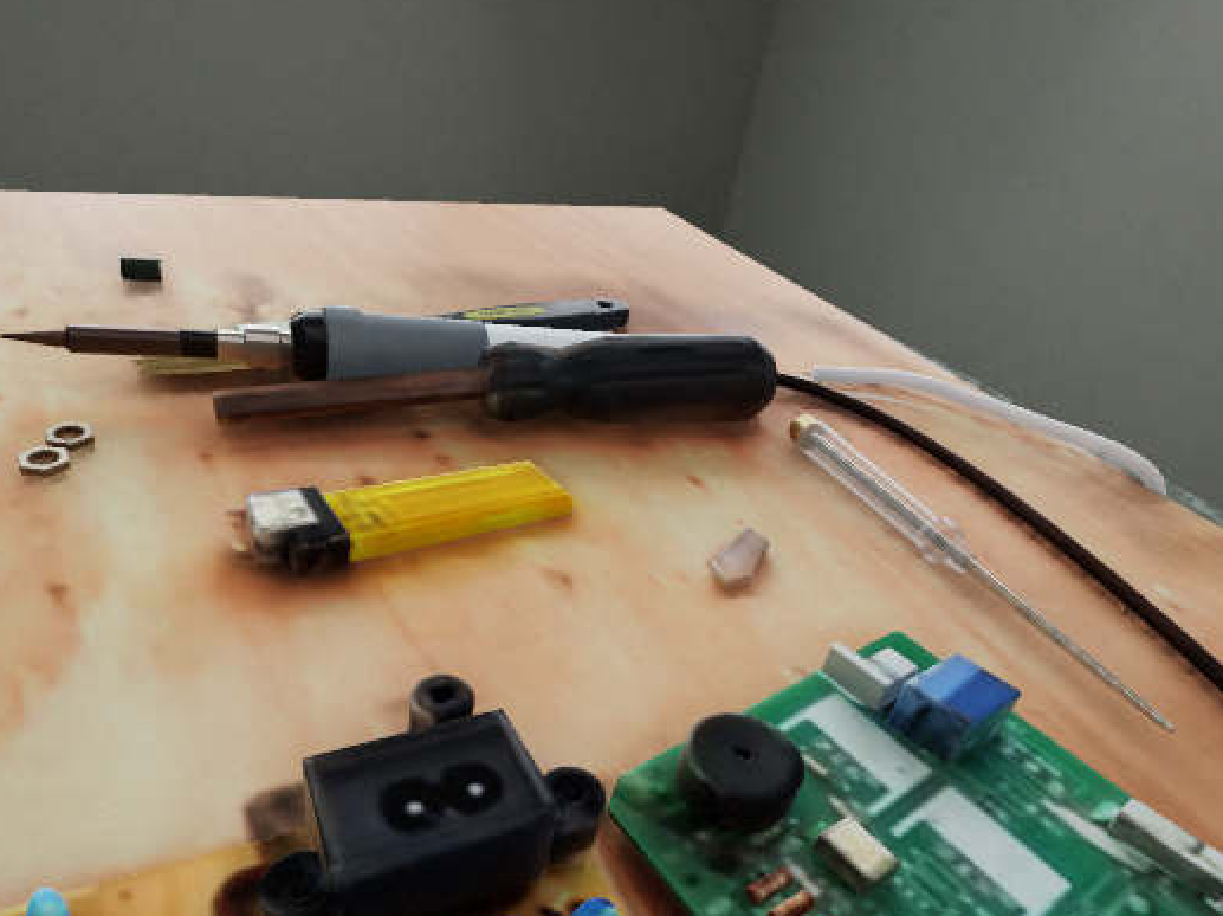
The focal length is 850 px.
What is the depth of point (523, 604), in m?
0.186
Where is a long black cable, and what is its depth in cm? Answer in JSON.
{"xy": [1209, 668], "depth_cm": 20.1}
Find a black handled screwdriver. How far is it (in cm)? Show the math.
Pixel: (630, 391)
Edge pixels: (495, 343), (495, 421)
Apparent size = 421 − 343 = 78 px
Actual size ≈ 2.2 cm
Depth = focal length × actual size / apparent size = 850 × 2.2 / 78 = 24.0 cm
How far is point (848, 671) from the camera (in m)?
0.167
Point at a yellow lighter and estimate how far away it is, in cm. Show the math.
Pixel: (374, 510)
Edge pixels: (248, 536), (572, 500)
Apparent size = √((572 − 248)² + (536 − 500)²) = 326 px
Actual size ≈ 7.7 cm
Depth = focal length × actual size / apparent size = 850 × 7.7 / 326 = 20.1 cm
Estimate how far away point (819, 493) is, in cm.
24.7
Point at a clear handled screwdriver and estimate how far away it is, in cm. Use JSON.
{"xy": [930, 545], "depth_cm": 21.9}
